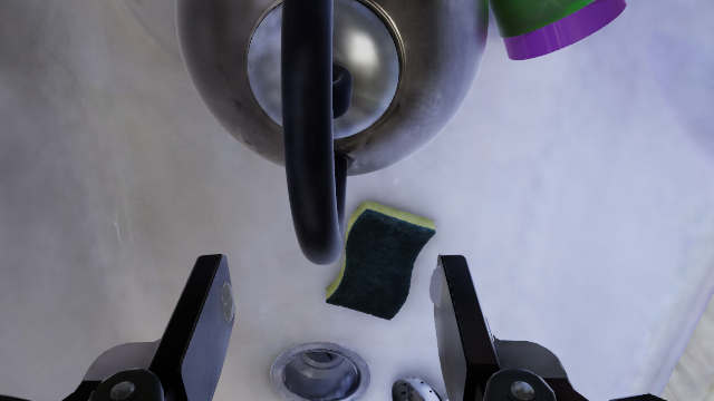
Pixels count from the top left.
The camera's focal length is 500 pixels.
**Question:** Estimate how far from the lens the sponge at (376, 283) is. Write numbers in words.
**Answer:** four hundred seventy-three millimetres

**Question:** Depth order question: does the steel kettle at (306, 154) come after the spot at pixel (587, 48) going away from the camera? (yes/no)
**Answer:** no

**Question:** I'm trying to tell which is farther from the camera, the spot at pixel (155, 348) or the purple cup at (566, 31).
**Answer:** the purple cup at (566, 31)

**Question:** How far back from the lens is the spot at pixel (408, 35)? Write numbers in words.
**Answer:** two hundred forty-one millimetres

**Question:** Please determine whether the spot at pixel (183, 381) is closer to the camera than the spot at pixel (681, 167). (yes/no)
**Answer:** yes

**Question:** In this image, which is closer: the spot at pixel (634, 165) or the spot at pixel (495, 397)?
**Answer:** the spot at pixel (495, 397)

